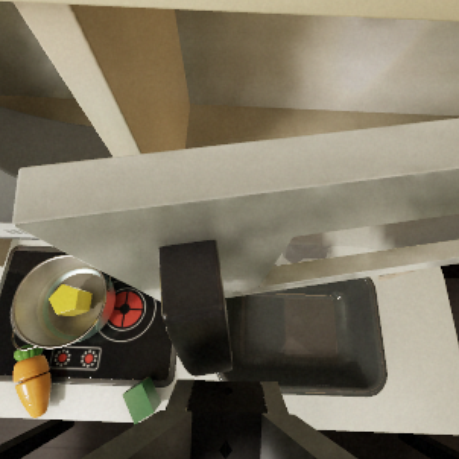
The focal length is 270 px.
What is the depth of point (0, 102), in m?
0.20
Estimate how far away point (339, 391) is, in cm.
37.3
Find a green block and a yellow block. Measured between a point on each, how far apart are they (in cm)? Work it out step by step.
Green block: at (139, 409), depth ≈ 33.2 cm
Yellow block: at (76, 304), depth ≈ 36.6 cm
Offset across the image ≈ 15.2 cm
Depth offset = 36.6 − 33.2 = 3.4 cm
Distance = √(offset across the image² + depth offset²) = √(15.2² + 3.4²) = 15.6 cm
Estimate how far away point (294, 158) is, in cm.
4.3
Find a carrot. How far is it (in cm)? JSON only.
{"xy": [35, 388], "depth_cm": 34.1}
